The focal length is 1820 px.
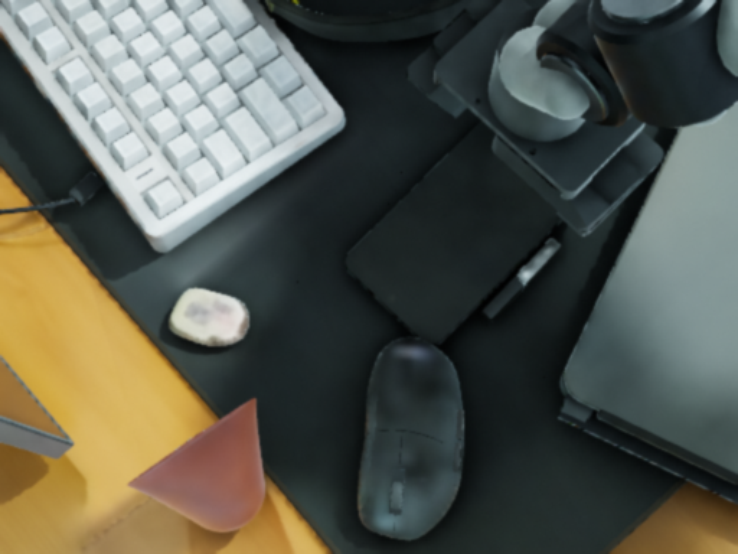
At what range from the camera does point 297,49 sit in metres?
1.105

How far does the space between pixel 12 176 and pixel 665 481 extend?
16.70 inches

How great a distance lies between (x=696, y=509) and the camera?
1.037 m

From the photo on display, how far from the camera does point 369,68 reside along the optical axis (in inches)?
43.34

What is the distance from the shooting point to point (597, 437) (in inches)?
41.14

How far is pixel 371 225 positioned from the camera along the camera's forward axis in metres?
1.078

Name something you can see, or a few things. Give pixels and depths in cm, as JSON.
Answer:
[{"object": "small slim stick", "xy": [496, 305], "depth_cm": 105.4}, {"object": "whitish eraser", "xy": [206, 323], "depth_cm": 105.2}, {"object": "black mouse", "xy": [401, 473], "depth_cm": 100.5}]

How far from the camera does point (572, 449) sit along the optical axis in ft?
3.424

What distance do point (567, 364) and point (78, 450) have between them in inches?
11.31

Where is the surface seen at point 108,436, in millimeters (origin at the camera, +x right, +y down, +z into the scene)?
(-151, 92, 1055)

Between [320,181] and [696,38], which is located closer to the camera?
[696,38]

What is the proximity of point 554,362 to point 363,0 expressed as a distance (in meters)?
0.251

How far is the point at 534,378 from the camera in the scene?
1054mm

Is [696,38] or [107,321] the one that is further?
[107,321]

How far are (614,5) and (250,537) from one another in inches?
15.79

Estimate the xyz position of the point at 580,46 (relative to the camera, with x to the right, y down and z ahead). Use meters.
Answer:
(0.098, -0.106, 0.842)

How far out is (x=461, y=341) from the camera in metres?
1.060

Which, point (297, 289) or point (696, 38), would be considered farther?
point (297, 289)
